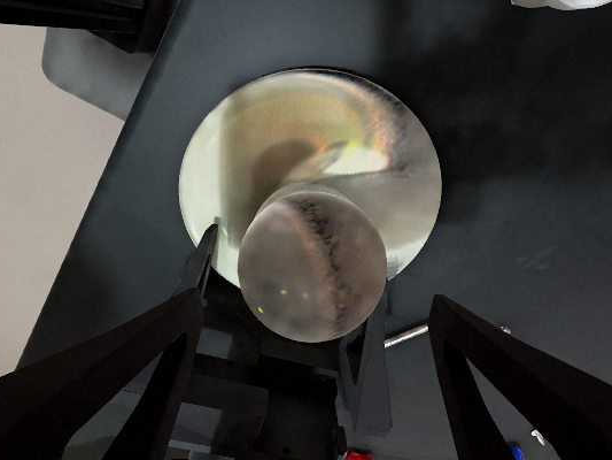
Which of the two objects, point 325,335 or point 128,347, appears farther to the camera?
point 325,335

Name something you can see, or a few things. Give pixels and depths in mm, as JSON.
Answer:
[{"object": "light bulb", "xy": [303, 289], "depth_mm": 107}]

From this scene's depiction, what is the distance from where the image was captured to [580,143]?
0.175 metres

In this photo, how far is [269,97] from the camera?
0.157 metres

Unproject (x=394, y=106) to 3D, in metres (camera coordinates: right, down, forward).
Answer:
(0.042, -0.059, 0.159)

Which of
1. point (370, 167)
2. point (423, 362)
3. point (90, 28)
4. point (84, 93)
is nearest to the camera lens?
point (370, 167)

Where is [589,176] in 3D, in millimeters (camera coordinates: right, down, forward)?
(160, -30, 184)

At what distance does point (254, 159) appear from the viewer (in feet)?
0.521

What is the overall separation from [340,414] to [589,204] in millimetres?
244

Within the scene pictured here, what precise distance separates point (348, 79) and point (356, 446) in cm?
31.6

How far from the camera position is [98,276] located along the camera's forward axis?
231 millimetres

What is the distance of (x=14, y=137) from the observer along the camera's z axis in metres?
0.931

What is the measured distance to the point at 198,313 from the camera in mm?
114

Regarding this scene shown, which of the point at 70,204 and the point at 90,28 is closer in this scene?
the point at 90,28

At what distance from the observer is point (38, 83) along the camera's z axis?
0.862 m

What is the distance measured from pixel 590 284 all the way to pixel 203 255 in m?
0.246

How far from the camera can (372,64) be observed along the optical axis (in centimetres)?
16.3

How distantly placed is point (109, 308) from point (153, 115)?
144mm
